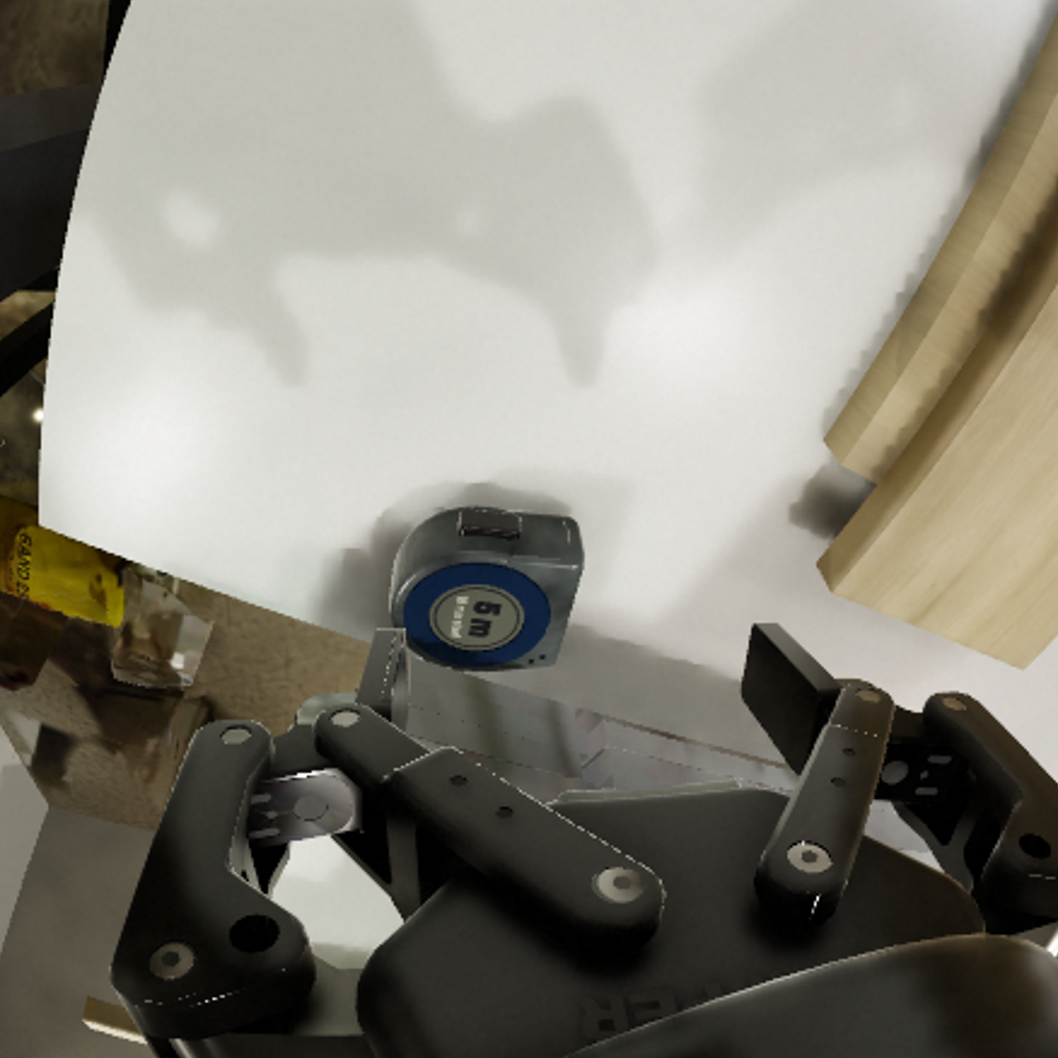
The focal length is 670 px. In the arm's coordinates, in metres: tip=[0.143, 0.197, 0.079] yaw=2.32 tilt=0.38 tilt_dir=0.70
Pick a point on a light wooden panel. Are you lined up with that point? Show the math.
Light wooden panel: pixel (1042, 141)
Where the gripper would land: (547, 457)
Error right in the image ≈ 0.156 m
Error up in the image ≈ 0.147 m
Image right, in the arm's axes = (cos(yaw), sin(yaw)) = (cos(2.32), sin(2.32)) = (-0.681, 0.732)
Image up, in the arm's axes = (-sin(yaw), cos(yaw)) = (-0.732, -0.681)
Move = error right * image right + error up * image up = 0.156 * (-0.681, 0.732) + 0.147 * (-0.732, -0.681) = (-0.214, 0.014) m
Goal = tip + move = (0.143, 0.197) + (-0.214, 0.014) = (-0.071, 0.211) m
Length of the move = sqrt((-0.214)^2 + 0.014^2) = 0.214 m
Lined up (within 0.02 m)? 0.214 >= 0.02, so no
